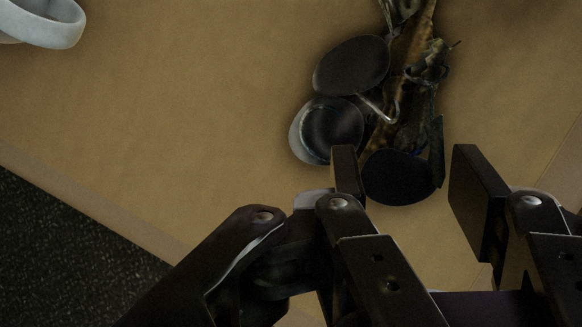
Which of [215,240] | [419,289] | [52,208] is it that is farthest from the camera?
[52,208]

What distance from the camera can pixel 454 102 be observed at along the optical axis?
0.230m

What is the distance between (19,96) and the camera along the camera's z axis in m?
0.300

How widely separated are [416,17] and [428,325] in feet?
0.552

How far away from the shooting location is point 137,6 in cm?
26.6

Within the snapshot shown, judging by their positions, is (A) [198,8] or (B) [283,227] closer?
(B) [283,227]

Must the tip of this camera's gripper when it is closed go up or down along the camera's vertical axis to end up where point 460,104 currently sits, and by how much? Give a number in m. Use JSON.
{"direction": "up", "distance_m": 0.028}

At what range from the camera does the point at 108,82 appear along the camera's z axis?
0.281m

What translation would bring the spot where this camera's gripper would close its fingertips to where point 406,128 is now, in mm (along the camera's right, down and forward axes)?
(13, -17, 50)

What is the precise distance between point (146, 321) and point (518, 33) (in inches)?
7.61

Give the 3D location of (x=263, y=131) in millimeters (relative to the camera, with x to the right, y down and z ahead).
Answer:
(-14, -16, 260)

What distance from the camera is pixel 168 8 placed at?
26.1cm

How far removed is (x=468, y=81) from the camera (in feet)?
0.742

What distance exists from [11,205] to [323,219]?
28.67 inches

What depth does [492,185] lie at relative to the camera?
13.8 centimetres

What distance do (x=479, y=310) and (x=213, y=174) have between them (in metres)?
0.196

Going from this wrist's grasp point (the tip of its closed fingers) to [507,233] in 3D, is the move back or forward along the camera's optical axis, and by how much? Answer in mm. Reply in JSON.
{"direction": "back", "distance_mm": 46}

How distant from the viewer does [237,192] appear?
0.271 m

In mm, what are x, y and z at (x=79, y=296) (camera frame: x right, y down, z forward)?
(-297, 187, 725)

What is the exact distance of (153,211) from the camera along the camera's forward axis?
29.0cm

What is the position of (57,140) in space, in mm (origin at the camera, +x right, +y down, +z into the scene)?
(-136, -13, 299)

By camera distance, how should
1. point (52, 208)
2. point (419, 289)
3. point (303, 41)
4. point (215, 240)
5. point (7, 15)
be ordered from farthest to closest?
point (52, 208)
point (303, 41)
point (7, 15)
point (215, 240)
point (419, 289)

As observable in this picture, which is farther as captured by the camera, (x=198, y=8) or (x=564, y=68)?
(x=198, y=8)

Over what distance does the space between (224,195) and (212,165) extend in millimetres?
17

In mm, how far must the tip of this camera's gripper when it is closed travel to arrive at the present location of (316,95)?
87

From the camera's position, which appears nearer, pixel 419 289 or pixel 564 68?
pixel 419 289
